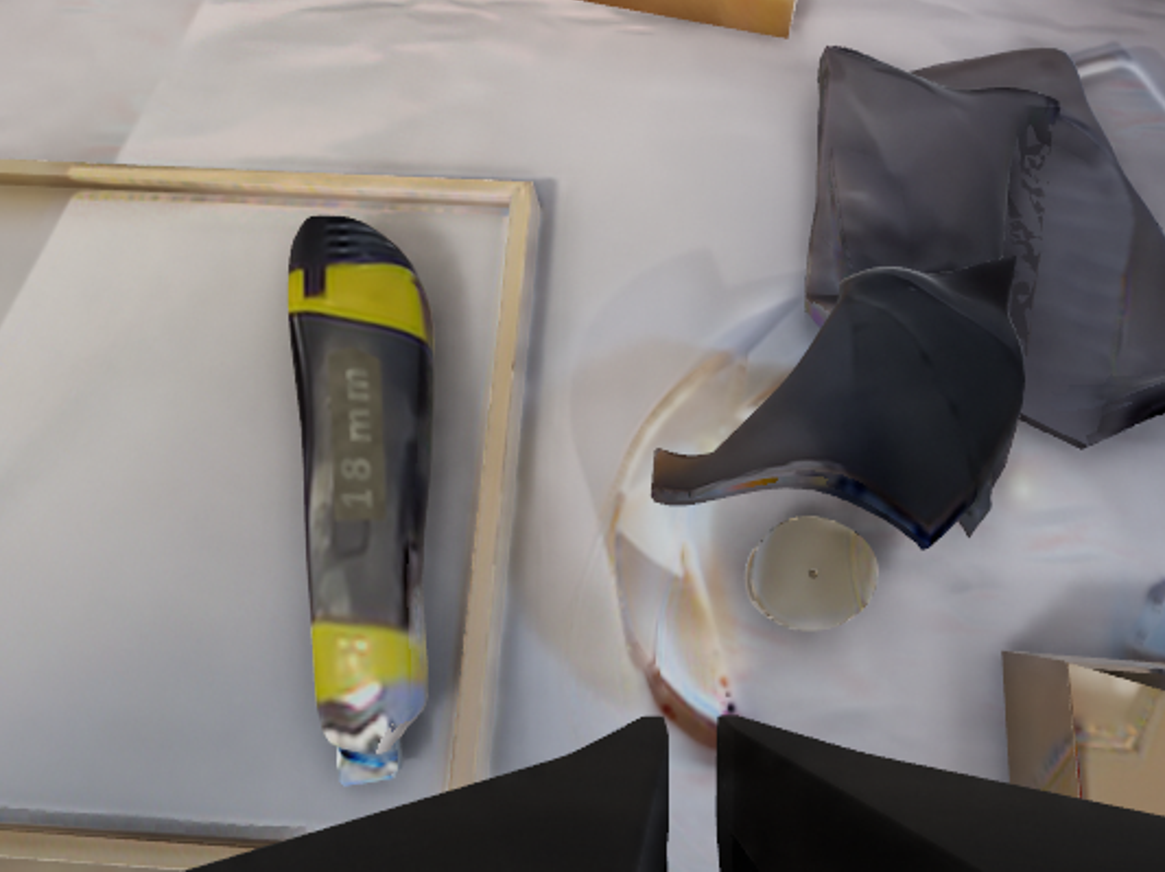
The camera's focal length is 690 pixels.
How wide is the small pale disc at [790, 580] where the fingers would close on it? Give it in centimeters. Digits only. 3
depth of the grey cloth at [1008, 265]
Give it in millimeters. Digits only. 200
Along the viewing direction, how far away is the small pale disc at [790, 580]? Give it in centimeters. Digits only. 19
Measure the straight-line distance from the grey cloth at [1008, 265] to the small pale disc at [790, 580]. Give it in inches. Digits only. 4
